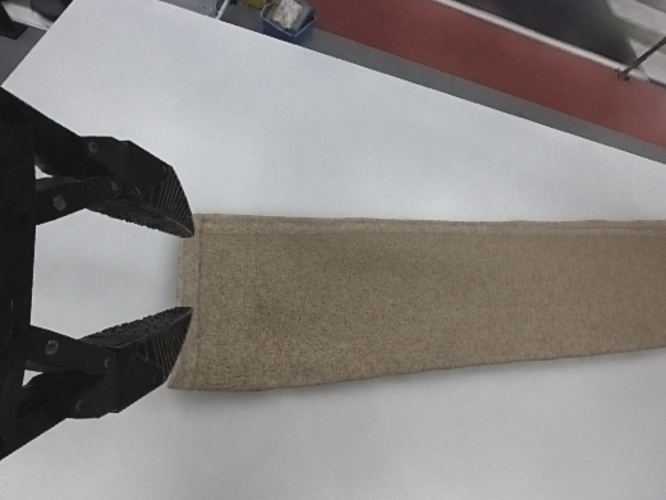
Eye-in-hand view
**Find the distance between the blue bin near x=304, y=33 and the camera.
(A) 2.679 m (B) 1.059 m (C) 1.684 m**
C

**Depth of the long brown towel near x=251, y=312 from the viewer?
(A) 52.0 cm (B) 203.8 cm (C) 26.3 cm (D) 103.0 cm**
C

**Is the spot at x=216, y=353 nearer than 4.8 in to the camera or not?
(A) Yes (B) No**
B

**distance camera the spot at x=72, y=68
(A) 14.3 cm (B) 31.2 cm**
B

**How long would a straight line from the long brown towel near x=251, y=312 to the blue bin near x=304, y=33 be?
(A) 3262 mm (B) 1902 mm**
B

